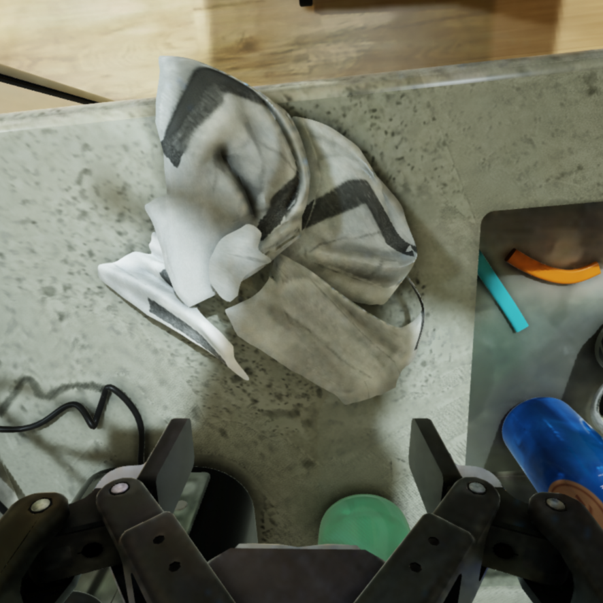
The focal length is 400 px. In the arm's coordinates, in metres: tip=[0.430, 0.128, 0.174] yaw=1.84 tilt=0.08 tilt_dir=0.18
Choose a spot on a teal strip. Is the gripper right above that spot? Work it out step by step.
Teal strip: at (506, 304)
Spot straight below the gripper: (304, 331)
Gap right in the image ~ 0.229 m
Gap up in the image ~ -0.047 m, ignoring height (the point only appears above the landing spot because of the viewpoint)
Image right, in the arm's axes = (cos(yaw), sin(yaw)) = (cos(1.84), sin(1.84)) = (-0.266, 0.964)
Image up, in the arm's axes = (-sin(yaw), cos(yaw)) = (-0.964, -0.266)
Move = gap right * image right + gap up * image up = 0.229 * (-0.266, 0.964) + (-0.047) * (-0.964, -0.266) = (-0.016, 0.233) m
Target = tip + move = (0.430, 0.128) + (-0.016, 0.233) = (0.414, 0.361) m
Length of the move = sqrt((-0.016)**2 + 0.233**2) = 0.234 m
Lined up (within 0.02 m)? 0.234 >= 0.02, so no
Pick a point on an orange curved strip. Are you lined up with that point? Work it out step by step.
Orange curved strip: at (582, 272)
Spot straight below the gripper: (304, 331)
Gap right in the image ~ 0.306 m
Gap up in the image ~ -0.008 m, ignoring height (the point only appears above the landing spot because of the viewpoint)
Image right, in the arm's axes = (cos(yaw), sin(yaw)) = (cos(1.84), sin(1.84)) = (-0.266, 0.964)
Image up, in the arm's axes = (-sin(yaw), cos(yaw)) = (-0.964, -0.266)
Move = gap right * image right + gap up * image up = 0.306 * (-0.266, 0.964) + (-0.008) * (-0.964, -0.266) = (-0.074, 0.297) m
Target = tip + move = (0.430, 0.128) + (-0.074, 0.297) = (0.356, 0.425) m
Length of the move = sqrt((-0.074)**2 + 0.297**2) = 0.306 m
Lined up (within 0.02 m)? 0.306 >= 0.02, so no
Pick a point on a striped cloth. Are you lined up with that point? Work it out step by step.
Striped cloth: at (251, 163)
Spot straight below the gripper: (304, 331)
Gap right in the image ~ -0.032 m
Gap up in the image ~ 0.104 m
Image right, in the arm's axes = (cos(yaw), sin(yaw)) = (cos(1.84), sin(1.84)) = (-0.266, 0.964)
Image up, in the arm's axes = (-sin(yaw), cos(yaw)) = (-0.964, -0.266)
Move = gap right * image right + gap up * image up = -0.032 * (-0.266, 0.964) + 0.104 * (-0.964, -0.266) = (-0.092, -0.059) m
Target = tip + move = (0.430, 0.128) + (-0.092, -0.059) = (0.338, 0.069) m
Length of the move = sqrt((-0.092)**2 + (-0.059)**2) = 0.109 m
Lined up (within 0.02 m)? 0.109 >= 0.02, so no
